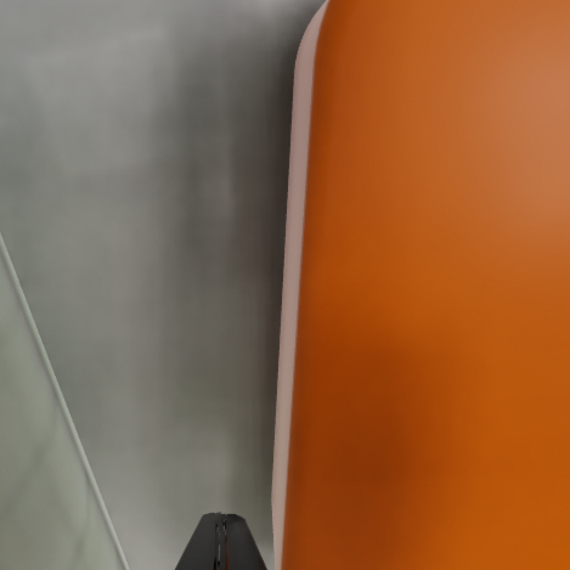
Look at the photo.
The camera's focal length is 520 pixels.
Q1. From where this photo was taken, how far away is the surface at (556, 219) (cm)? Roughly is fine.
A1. 8cm.

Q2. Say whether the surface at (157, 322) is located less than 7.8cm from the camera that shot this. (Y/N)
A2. N.

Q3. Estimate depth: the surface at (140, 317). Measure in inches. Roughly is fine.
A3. 6in.

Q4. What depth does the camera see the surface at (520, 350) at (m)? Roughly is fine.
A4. 0.09m.

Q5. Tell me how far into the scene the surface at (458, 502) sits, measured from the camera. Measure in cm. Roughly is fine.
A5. 10cm.

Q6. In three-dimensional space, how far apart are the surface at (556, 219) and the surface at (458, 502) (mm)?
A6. 53mm.

